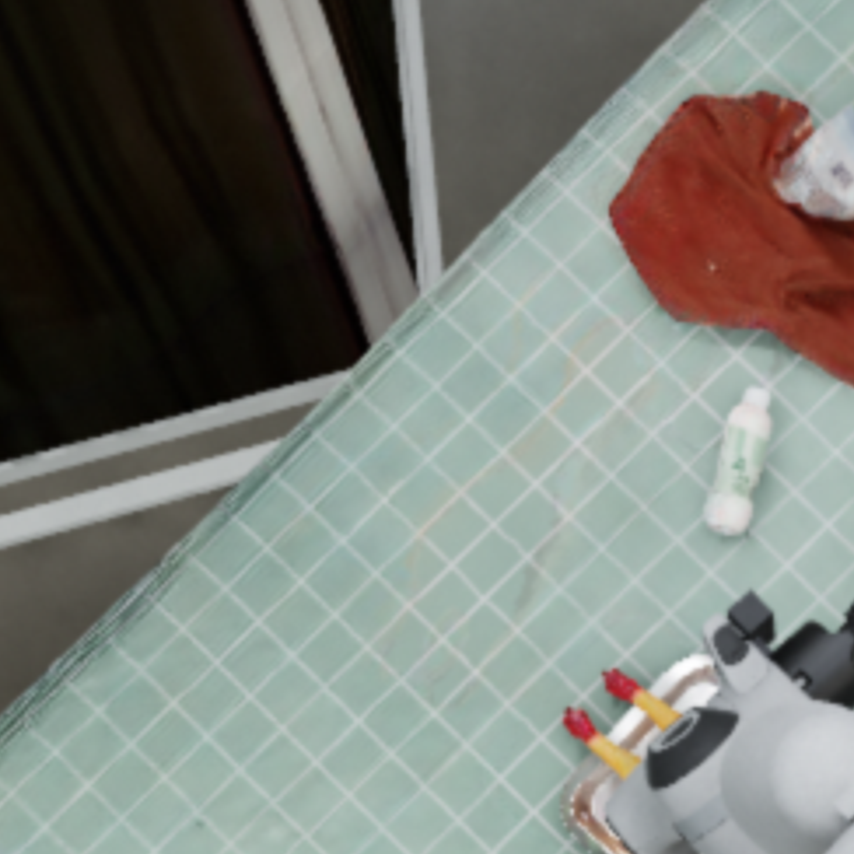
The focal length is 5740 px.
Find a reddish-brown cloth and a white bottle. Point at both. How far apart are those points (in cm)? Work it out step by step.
Reddish-brown cloth: at (691, 187), depth ≈ 468.4 cm
White bottle: at (740, 432), depth ≈ 461.1 cm
Offset in the image plane ≈ 20.9 cm
Depth offset = 468.4 - 461.1 = 7.3 cm
Distance = sqrt(offset in the image plane^2 + depth offset^2) = sqrt(20.9^2 + 7.3^2) = 22.1 cm
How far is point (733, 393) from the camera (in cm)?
465.3
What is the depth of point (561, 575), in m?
4.629
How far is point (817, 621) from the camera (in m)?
4.615
